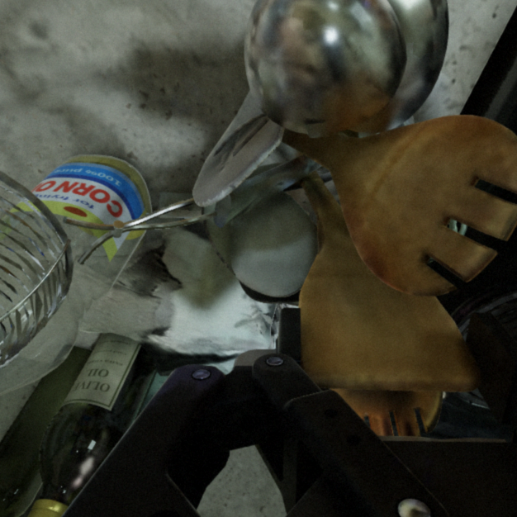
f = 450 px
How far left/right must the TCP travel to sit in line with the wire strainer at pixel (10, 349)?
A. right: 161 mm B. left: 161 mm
B.
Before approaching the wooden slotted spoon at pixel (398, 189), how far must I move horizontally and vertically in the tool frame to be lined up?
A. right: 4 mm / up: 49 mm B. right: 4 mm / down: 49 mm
A.
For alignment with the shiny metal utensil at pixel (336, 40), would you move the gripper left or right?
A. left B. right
A.
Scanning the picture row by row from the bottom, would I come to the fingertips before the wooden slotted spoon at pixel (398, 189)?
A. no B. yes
B.
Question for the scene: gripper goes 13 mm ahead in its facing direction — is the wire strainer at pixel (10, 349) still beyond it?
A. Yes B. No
A.
